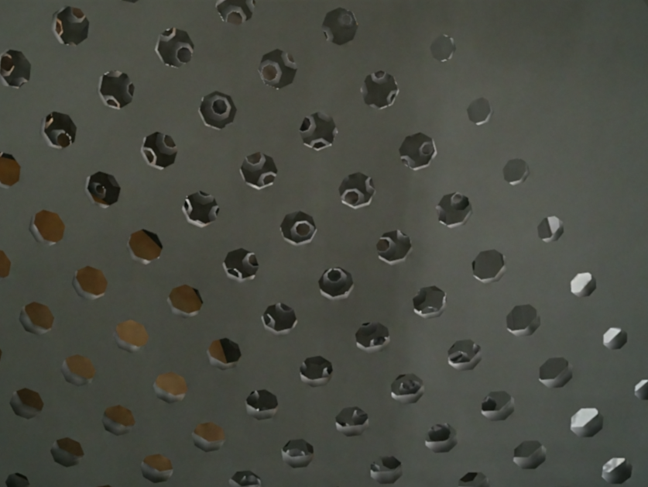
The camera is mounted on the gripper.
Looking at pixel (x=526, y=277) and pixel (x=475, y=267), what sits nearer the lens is pixel (x=526, y=277).
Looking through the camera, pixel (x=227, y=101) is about 11.0 cm away.
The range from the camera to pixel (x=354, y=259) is 4.9 cm.
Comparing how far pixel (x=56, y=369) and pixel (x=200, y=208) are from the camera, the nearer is pixel (x=56, y=369).
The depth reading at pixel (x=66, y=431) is 5.2 cm.
